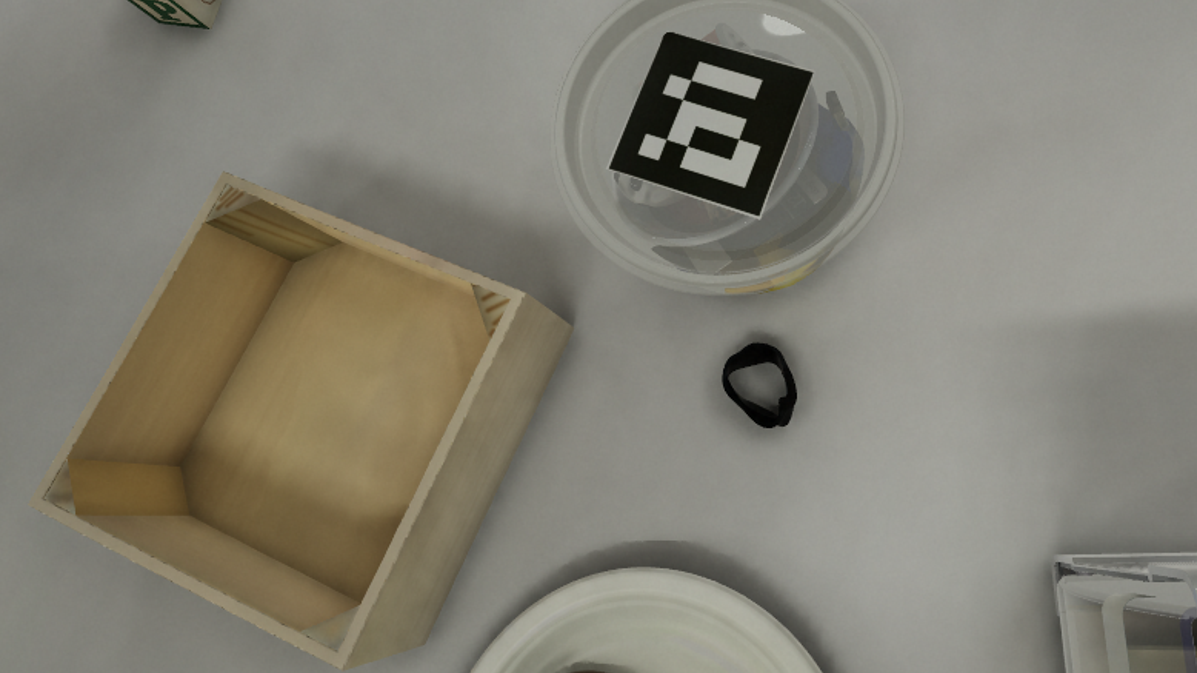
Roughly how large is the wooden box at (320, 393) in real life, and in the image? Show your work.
Real size ~ 13.2 cm
Edges: (212, 602), (399, 241)
Size in pixels = sqrt((399 - 212)**2 + (602 - 241)**2) = 407 px
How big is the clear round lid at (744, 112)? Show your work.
Real size ~ 11.9 cm
Edges: (603, 254), (850, 7)
Size in pixels = sqrt((850 - 603)**2 + (254 - 7)**2) = 349 px
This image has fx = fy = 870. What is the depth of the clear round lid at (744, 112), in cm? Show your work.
Distance = focal length * real size / size in pixels = 870 * 11.9 / 349 = 29.7 cm
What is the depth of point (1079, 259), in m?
0.346
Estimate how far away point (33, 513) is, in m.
0.367
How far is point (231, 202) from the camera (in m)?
0.327
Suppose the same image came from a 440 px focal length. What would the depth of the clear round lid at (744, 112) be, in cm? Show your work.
Distance = focal length * real size / size in pixels = 440 * 11.9 / 349 = 15.0 cm
